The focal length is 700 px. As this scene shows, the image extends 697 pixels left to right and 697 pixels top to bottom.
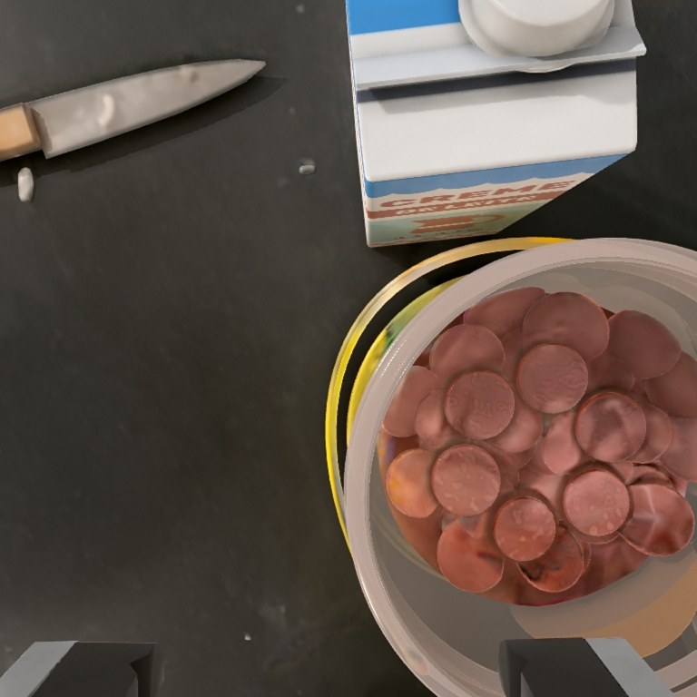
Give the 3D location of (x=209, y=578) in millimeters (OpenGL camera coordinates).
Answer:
(-84, -139, -420)

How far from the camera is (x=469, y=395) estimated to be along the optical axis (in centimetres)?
34.1

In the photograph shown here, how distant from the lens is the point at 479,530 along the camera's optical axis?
0.342m

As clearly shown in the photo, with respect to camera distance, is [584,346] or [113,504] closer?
[584,346]

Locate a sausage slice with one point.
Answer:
(470, 466)

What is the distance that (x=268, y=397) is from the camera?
0.415 meters

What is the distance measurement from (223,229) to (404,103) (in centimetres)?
23.4

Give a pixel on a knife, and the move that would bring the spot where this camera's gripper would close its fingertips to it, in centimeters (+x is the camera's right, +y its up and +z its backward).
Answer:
(98, 112), offset (-14.0, 17.8, -30.8)

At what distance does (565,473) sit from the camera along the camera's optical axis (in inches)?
13.70

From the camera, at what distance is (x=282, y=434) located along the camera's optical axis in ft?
1.364

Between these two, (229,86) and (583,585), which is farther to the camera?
(229,86)

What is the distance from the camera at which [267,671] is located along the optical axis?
0.422 metres

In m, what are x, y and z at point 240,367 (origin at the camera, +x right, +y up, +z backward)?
(-0.064, -0.011, -0.414)

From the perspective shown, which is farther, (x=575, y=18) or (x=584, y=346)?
(x=584, y=346)

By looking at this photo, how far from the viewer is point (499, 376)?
0.341 metres

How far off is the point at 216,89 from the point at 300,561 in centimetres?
28.0

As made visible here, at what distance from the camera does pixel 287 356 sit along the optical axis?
16.29 inches

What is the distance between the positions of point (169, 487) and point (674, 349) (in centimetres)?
28.7

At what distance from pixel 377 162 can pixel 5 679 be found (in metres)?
0.158
